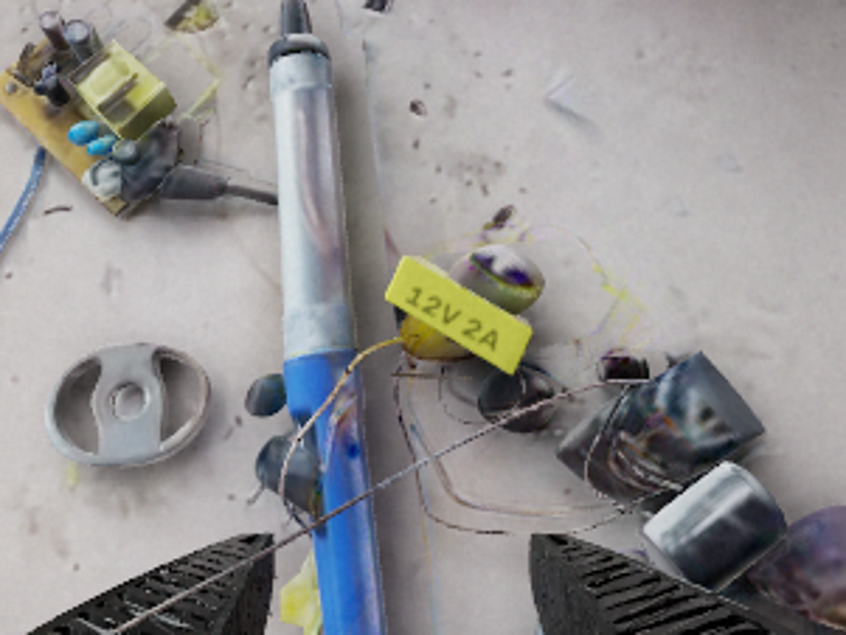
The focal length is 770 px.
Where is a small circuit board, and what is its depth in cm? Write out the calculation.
Pixel: (133, 150)
Edges: (84, 185), (171, 97)
Size in the image = sqrt((171 - 84)^2 + (185 - 97)^2) = 124 px
Real size ≈ 3.4 cm
Distance from the camera = focal length * real size / size in the image = 770 * 3.4 / 124 = 21.1 cm
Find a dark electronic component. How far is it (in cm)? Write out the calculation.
Pixel: (656, 445)
Edges: (590, 486), (730, 384)
Size in the image = sqrt((730 - 590)^2 + (486 - 384)^2) = 173 px
Real size ≈ 4.3 cm
Distance from the camera = focal length * real size / size in the image = 770 * 4.3 / 173 = 19.1 cm
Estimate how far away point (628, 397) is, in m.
0.184
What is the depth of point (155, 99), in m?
0.211
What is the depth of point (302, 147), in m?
0.200
